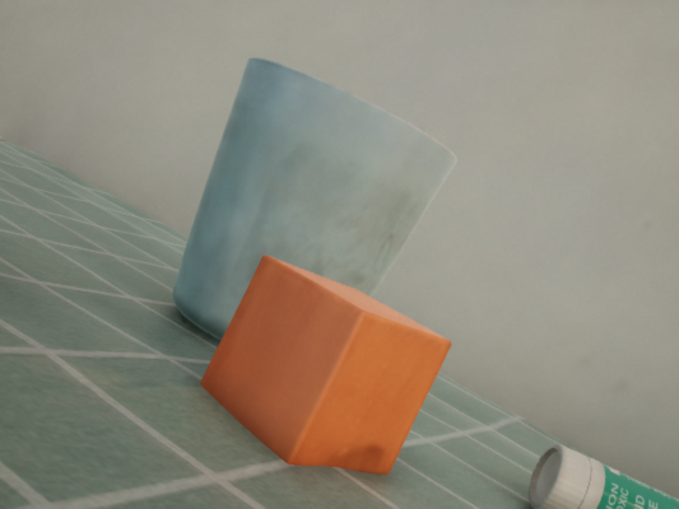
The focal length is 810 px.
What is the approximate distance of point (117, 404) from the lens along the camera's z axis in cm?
15.5

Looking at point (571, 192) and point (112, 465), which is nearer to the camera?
point (112, 465)

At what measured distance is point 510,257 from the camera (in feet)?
1.28

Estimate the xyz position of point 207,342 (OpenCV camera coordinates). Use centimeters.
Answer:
(-3.9, 2.6, 24.0)

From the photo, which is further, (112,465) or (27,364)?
(27,364)

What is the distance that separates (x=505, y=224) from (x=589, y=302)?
0.06 meters

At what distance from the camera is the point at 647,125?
1.222ft

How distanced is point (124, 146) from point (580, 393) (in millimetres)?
313

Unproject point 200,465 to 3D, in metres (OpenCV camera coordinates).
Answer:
(-0.025, 0.038, 0.145)

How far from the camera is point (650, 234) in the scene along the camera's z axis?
0.36 m

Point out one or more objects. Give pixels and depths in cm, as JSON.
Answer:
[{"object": "orange block", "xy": [291, 379], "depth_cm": 17.0}]

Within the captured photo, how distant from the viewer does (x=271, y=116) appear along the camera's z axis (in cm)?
23.7

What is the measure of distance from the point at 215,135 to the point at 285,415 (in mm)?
336

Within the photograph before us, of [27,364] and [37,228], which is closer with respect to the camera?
[27,364]

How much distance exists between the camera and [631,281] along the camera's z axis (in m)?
0.36

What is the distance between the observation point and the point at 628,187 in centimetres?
37.2

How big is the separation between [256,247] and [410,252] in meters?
0.19

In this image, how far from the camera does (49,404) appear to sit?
140mm
